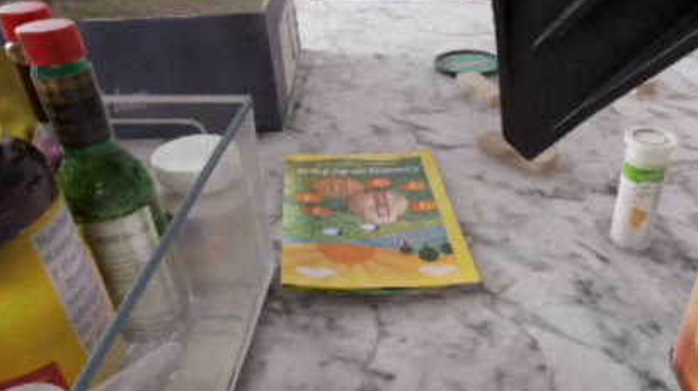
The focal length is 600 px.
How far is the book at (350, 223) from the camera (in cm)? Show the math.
Actual span ≈ 12.9 cm
Edge pixels: (282, 225), (457, 222)
Span in the image = √((457 − 282)² + (225 − 222)²) = 175 px
Depth = focal length × actual span / span in the image = 600 × 12.9 / 175 = 44.2 cm
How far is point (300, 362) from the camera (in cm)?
35.3
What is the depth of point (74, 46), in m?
0.273
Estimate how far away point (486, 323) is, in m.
0.380
